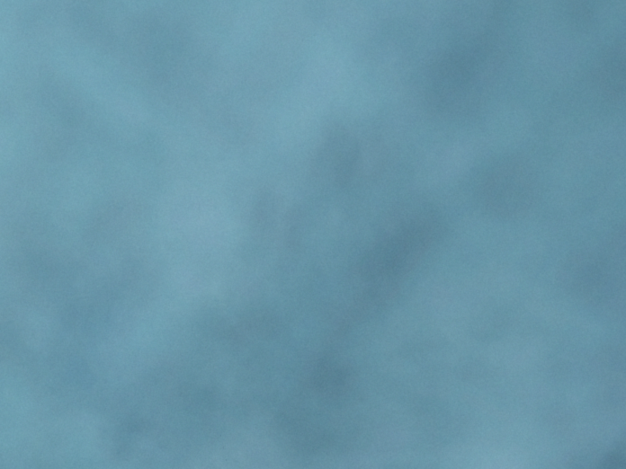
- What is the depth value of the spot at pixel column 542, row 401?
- around 0.095 metres
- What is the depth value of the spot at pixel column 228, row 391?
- around 0.092 metres
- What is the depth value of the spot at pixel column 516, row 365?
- around 0.094 metres
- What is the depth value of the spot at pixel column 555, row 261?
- around 0.091 metres
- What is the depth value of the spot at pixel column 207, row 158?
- around 0.084 metres
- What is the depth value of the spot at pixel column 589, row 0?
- around 0.083 metres
